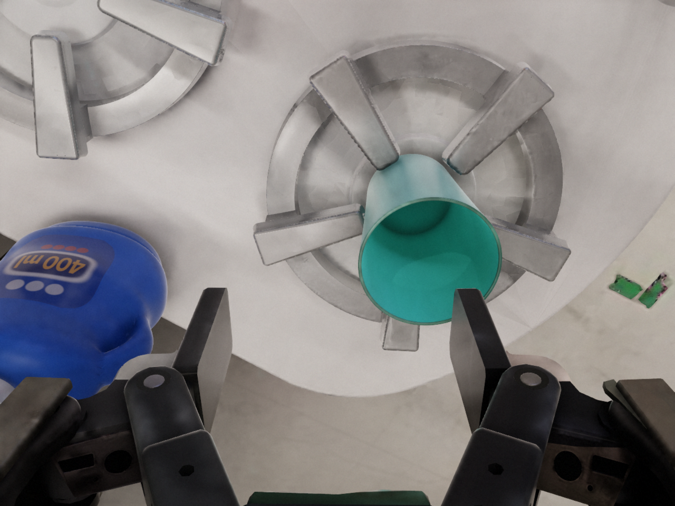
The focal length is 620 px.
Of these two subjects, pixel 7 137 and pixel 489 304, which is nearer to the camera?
pixel 7 137

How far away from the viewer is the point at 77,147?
24.8cm

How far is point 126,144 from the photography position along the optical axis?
0.898 feet

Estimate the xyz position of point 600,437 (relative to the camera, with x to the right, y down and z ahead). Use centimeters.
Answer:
(5.1, 3.5, 11.8)

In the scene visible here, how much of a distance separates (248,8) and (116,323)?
13.7 cm

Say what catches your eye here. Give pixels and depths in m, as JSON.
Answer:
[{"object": "teal cup", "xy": [447, 239], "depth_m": 0.258}]

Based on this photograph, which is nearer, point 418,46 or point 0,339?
point 0,339

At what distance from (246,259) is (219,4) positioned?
116 mm

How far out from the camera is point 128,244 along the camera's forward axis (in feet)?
0.895

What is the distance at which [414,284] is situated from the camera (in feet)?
0.788

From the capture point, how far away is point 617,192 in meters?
0.282

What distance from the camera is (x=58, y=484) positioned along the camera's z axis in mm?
121

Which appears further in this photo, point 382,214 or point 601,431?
point 382,214

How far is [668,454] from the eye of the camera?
4.16 inches

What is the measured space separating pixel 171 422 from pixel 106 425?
0.016 m

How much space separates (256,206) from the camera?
286mm

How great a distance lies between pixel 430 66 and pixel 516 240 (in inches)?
3.25

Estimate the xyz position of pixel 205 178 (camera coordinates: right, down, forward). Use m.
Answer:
(-0.060, -0.034, 0.281)
